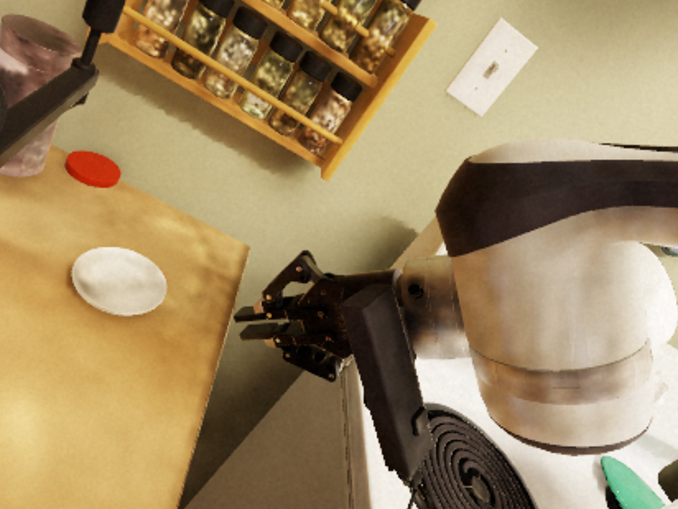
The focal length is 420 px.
[request] please estimate depth for the small white dish @ (99, 280)
[reply] 475 millimetres
[request] If you measured straight from the small white dish @ (99, 280) to the spot at pixel (357, 389) with a ruler, what would you get?
[reply] 362 millimetres
[request] Can you estimate how far the spot at pixel (321, 333) is from the spot at pixel (7, 117)?
[reply] 286 millimetres
[request] For this image, determine the depth of the spot at pixel (7, 117).
[reply] 228 millimetres
[request] From the camera, how far is the green round disc @ (634, 485)?
[reply] 830 millimetres
[request] What is the direct line distance between the spot at pixel (561, 325) and the red lid @ (101, 175)?
[reply] 609 millimetres
[request] Range to the red lid @ (101, 175)?
[reply] 593 millimetres
